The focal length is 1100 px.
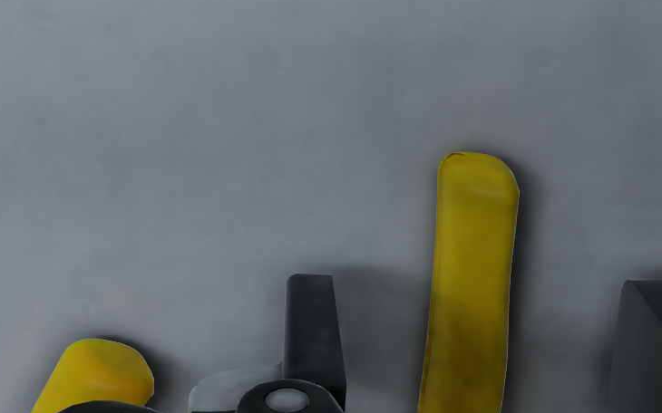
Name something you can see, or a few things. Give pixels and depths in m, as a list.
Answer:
- yellow fry [463, 243]: 0.168 m

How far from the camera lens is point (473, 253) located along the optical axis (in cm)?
16.8

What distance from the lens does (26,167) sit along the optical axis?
168 millimetres

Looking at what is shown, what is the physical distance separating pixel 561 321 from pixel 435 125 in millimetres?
40

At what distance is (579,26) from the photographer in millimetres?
164

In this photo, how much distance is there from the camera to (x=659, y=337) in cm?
15.1

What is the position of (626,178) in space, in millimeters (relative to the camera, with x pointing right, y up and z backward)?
(46, 4, -173)

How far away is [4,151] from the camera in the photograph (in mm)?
167

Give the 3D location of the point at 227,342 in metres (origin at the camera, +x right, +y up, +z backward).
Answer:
(-0.017, -0.022, -0.179)

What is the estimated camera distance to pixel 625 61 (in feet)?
0.546

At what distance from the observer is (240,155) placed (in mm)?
169

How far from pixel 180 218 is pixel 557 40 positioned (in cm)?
6.3

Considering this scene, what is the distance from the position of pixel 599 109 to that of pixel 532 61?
1.3 cm

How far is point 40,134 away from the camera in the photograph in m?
0.166

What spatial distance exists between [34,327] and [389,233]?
60 mm
